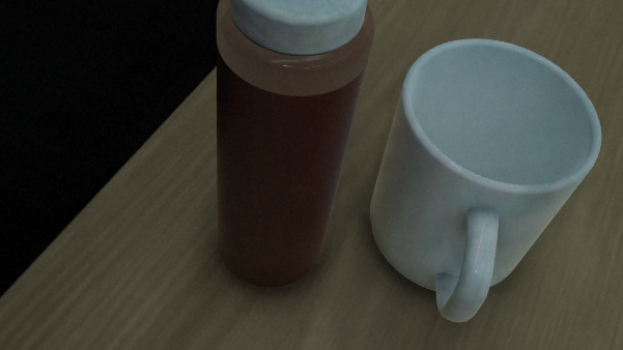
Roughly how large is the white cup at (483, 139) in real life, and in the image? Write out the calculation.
Actual size ≈ 10.9 cm
Edge pixels: (389, 262), (546, 59)
Size in the image = √((546 - 389)² + (262 - 59)²) = 257 px
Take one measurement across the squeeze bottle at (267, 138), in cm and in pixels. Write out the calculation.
Actual size ≈ 4.5 cm
Edge pixels: (216, 132), (346, 149)
Size in the image = √((346 - 216)² + (149 - 132)²) = 131 px
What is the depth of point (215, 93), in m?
0.373
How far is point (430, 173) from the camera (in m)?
0.256
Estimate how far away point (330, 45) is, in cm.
19.8
